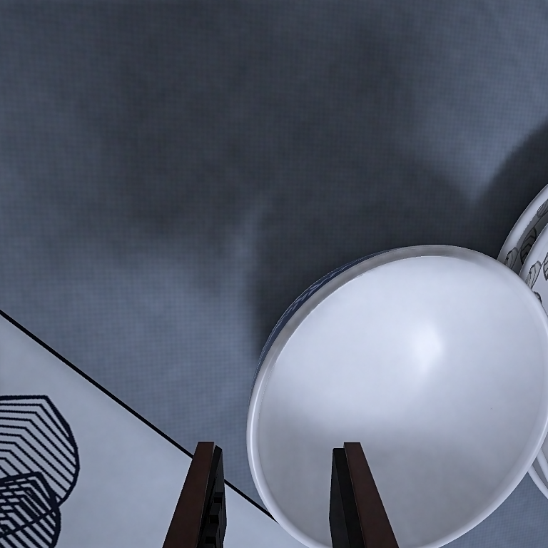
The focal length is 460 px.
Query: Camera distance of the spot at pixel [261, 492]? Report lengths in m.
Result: ~0.150 m
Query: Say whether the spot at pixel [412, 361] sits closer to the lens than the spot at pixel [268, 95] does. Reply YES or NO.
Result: NO
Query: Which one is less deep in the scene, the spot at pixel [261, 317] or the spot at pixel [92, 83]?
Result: the spot at pixel [92, 83]
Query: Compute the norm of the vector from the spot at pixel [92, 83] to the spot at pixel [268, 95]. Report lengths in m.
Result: ~0.065 m
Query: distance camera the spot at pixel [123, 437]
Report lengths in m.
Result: ~0.195 m
